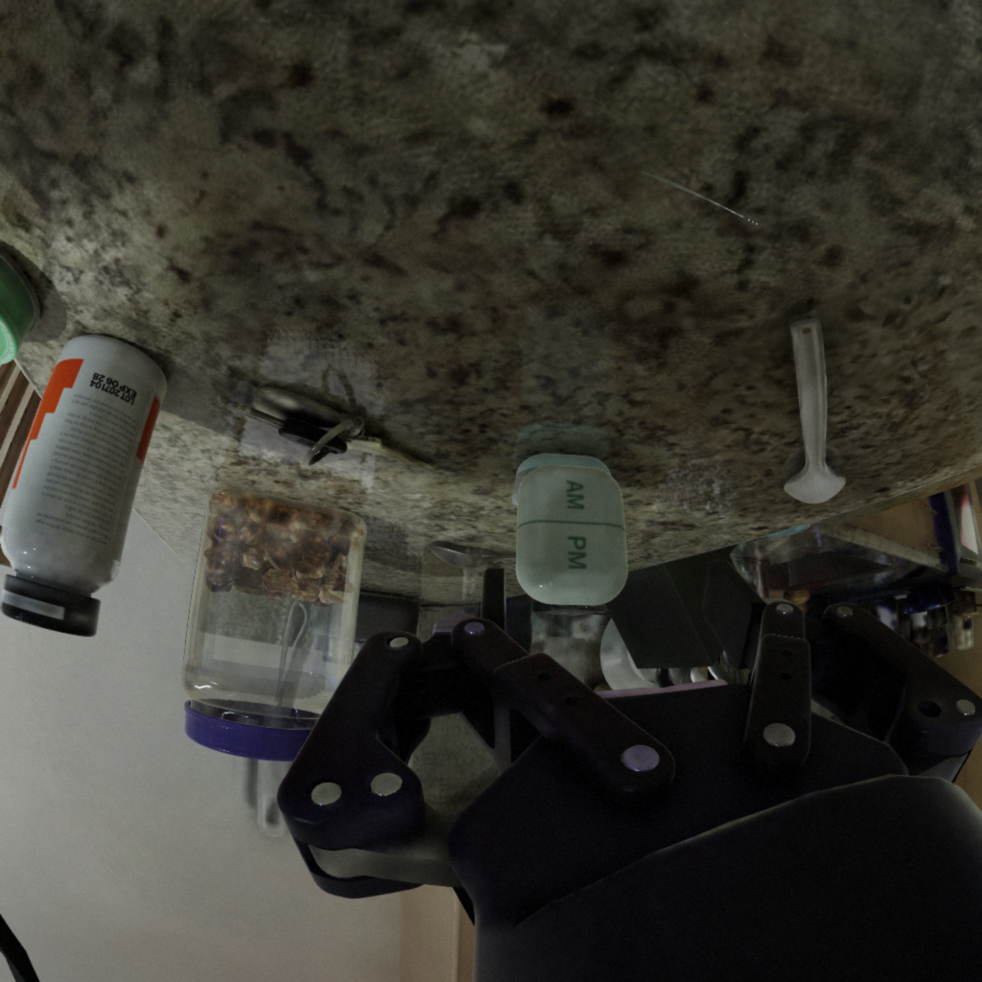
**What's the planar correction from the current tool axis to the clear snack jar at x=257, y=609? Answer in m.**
0.186 to the left, then 0.066 down

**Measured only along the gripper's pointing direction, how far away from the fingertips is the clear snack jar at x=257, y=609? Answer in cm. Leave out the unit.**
8.7

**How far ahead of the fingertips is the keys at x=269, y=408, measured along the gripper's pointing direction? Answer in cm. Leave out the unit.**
3.1

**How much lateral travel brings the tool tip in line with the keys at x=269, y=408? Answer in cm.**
13.1 to the left

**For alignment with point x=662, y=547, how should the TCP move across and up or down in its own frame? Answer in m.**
0.095 to the right, then 0.069 down

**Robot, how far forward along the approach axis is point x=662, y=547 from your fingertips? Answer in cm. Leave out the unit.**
21.0

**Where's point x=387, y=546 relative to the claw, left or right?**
left

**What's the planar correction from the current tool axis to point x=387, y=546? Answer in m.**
0.138 to the left, then 0.083 down

